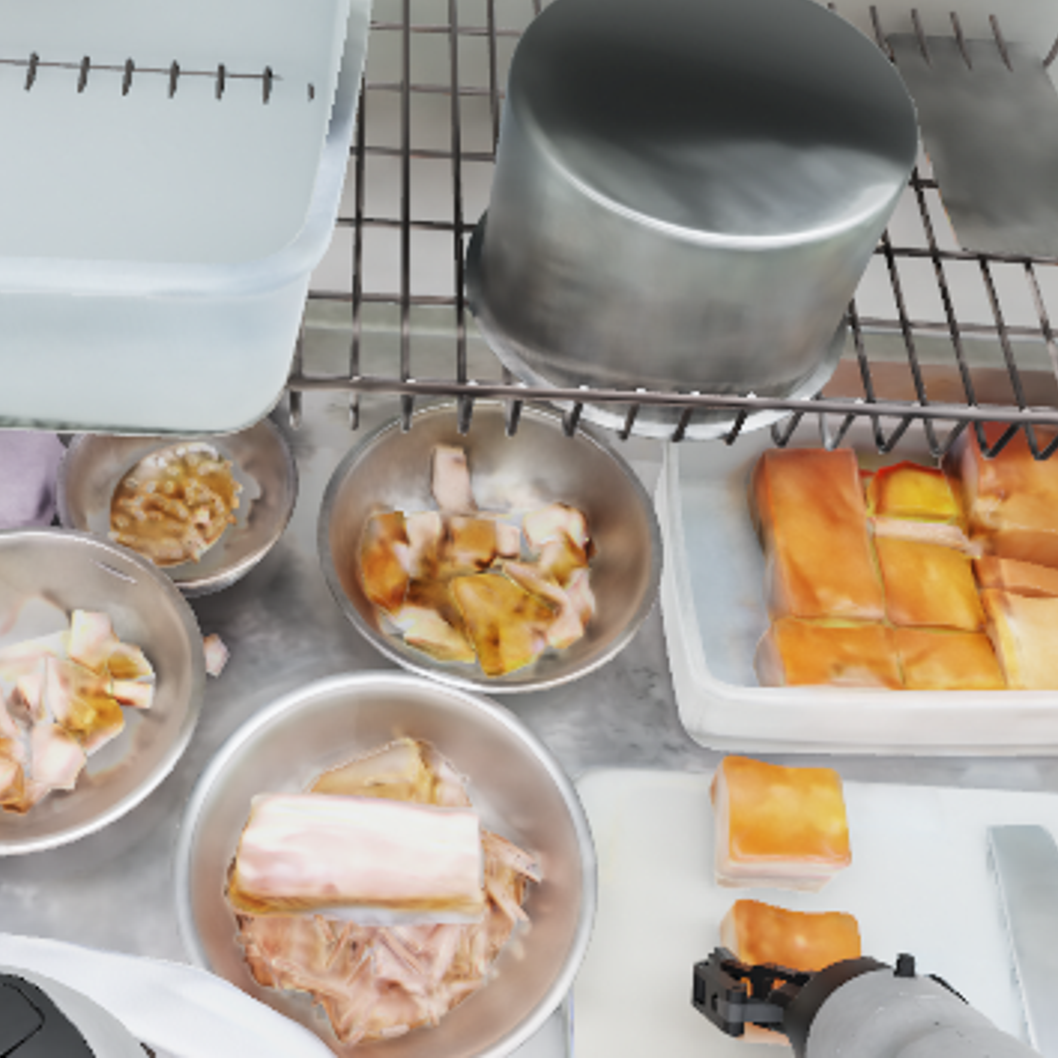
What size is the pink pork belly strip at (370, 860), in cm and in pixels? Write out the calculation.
Physical size ≈ 15.5 cm
Edge pixels: (236, 850), (483, 870)
Size in the image = √((483 - 236)² + (870 - 850)²) = 248 px
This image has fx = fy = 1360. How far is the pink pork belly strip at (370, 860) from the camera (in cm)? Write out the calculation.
Depth = focal length × physical size / size in the image = 1360 × 15.5 / 248 = 85.0 cm
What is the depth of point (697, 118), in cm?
57.4
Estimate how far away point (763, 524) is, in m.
1.089
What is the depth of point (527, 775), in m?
0.918
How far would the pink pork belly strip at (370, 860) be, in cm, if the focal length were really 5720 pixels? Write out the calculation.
Depth = focal length × physical size / size in the image = 5720 × 15.5 / 248 = 357.5 cm
